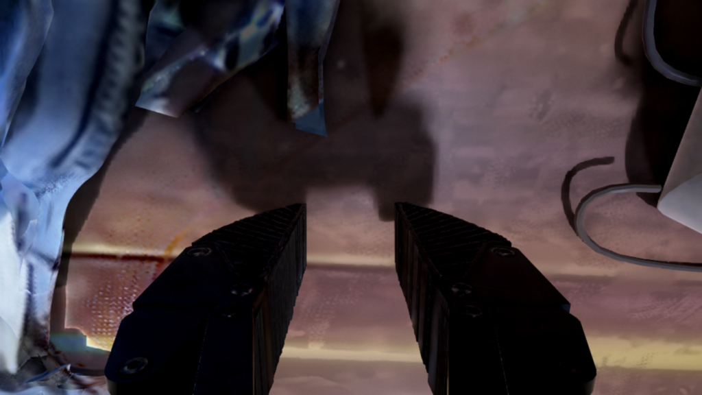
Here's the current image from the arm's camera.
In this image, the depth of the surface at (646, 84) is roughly 151 mm.
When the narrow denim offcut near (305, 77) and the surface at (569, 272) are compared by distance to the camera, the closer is the narrow denim offcut near (305, 77).
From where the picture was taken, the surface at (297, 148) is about 159 mm away.
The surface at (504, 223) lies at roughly 174 mm from the camera.
